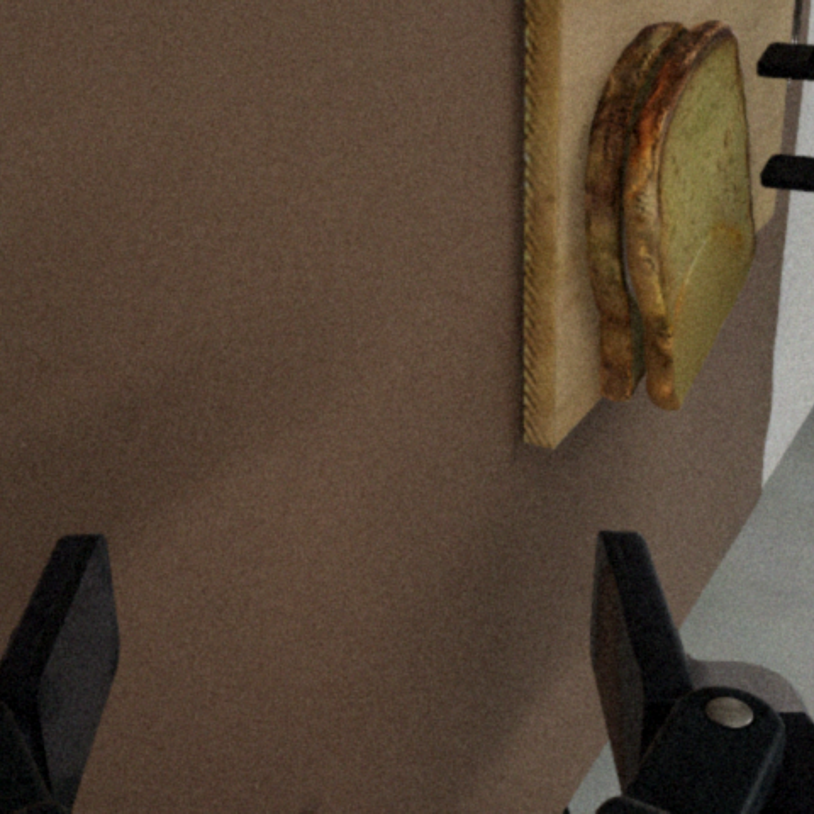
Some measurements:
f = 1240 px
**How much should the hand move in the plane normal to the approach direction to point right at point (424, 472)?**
0.017m to the right, 0.116m down.

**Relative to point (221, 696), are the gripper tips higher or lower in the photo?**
Higher.

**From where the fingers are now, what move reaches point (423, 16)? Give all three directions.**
0.014m to the right, 0.047m up, 0.249m forward.

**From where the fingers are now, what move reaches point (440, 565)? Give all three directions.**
0.023m to the right, 0.162m down, 0.259m forward.

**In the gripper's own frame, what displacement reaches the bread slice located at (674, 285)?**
0.121m to the right, 0.071m down, 0.329m forward.

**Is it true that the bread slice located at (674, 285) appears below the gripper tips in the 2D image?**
No.

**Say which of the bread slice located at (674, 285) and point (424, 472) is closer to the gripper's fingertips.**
Point (424, 472).

